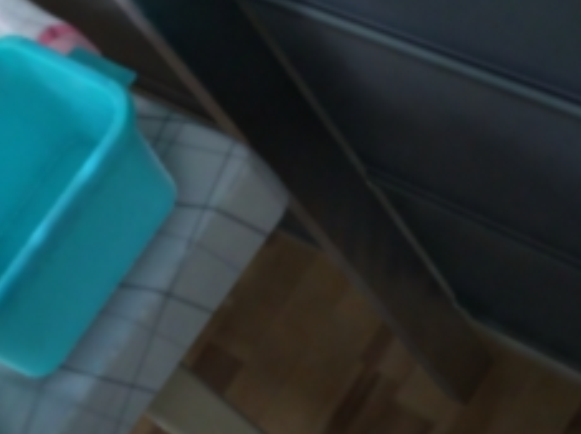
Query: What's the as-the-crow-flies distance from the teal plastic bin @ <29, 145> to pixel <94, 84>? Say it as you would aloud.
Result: one hundred twenty-four millimetres
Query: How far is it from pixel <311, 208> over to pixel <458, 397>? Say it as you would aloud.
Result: four hundred fifty-one millimetres
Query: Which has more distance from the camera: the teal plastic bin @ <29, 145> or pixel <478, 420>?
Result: pixel <478, 420>
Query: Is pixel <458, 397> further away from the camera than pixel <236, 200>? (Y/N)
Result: Y
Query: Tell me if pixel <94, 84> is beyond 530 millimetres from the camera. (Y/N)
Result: Y
